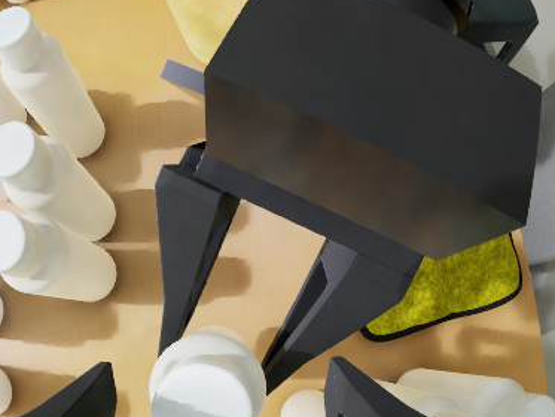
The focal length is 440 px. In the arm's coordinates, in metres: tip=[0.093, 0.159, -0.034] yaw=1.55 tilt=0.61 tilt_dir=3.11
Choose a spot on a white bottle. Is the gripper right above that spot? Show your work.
White bottle: at (21, 42)
Where the gripper would land: (220, 376)
Offset right in the image ≈ -0.098 m
Offset up in the image ≈ 0.136 m
Image right, in the arm's axes = (cos(yaw), sin(yaw)) = (cos(1.55), sin(1.55)) = (0.021, 1.000)
Image up, in the arm's axes = (-sin(yaw), cos(yaw)) = (-1.000, 0.021)
Move = offset right * image right + offset up * image up = -0.098 * (0.021, 1.000) + 0.136 * (-1.000, 0.021) = (-0.138, -0.095) m
Target = tip + move = (0.093, 0.159) + (-0.138, -0.095) = (-0.045, 0.064) m
Length of the move = sqrt((-0.138)^2 + (-0.095)^2) = 0.168 m
Lined up (within 0.02 m)? 0.168 >= 0.02, so no
